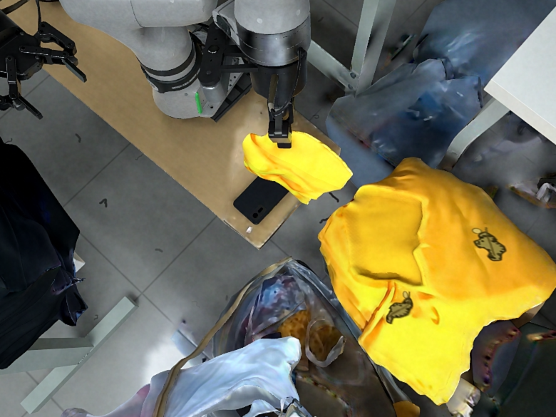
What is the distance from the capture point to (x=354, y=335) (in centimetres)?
112.8

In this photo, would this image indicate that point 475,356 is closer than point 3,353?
No

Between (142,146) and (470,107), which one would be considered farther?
(470,107)

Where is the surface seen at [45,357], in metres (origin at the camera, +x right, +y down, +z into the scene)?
(-0.579, 0.372, 1.245)

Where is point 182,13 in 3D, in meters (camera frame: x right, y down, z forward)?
(-0.153, -0.311, 0.794)

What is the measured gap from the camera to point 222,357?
3.060 feet

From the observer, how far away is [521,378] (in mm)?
1020

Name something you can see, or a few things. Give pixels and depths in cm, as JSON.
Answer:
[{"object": "tan strap", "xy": [162, 405], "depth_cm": 80.5}, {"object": "yellow shirt", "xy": [403, 331], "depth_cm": 96.2}, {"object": "crumpled yellow cloth", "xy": [315, 165], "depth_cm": 78.2}]

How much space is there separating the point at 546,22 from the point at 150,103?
0.866 m

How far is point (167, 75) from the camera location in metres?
0.969

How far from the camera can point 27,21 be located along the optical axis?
1.252 metres

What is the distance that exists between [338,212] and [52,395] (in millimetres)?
1076

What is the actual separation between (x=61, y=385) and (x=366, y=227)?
3.539ft

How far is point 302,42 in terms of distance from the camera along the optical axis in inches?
22.60

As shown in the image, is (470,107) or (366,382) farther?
(470,107)

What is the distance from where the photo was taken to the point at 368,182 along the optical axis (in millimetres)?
1490

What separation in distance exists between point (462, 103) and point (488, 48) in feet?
0.682

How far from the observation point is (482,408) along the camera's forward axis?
1014mm
